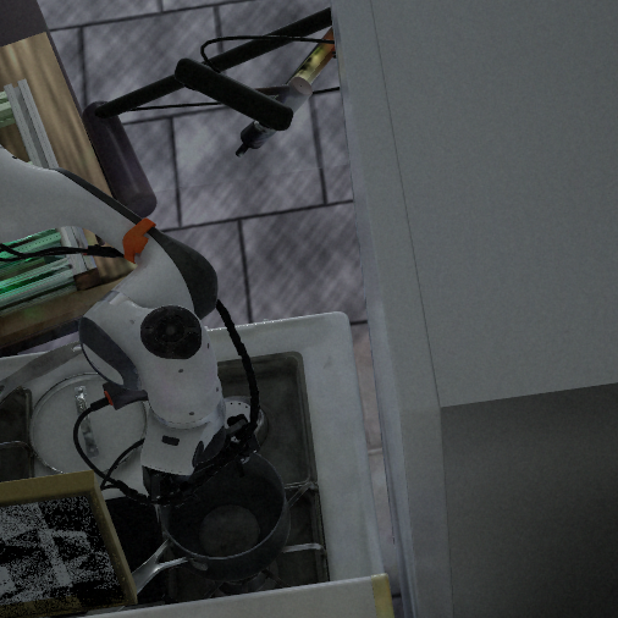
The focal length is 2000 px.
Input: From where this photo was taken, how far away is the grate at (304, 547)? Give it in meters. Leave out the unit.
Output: 2.65
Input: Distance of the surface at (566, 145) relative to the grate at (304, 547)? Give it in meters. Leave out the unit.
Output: 0.83
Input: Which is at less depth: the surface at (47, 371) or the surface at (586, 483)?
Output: surface at (586, 483)
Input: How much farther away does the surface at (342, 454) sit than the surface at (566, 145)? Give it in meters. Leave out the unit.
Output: 0.72
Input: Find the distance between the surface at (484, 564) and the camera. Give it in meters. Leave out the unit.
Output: 2.16
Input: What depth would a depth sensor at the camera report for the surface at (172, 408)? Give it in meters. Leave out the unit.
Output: 2.33
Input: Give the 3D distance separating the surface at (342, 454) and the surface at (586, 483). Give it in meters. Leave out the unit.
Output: 0.76
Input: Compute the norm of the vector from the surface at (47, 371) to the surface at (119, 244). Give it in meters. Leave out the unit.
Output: 0.40
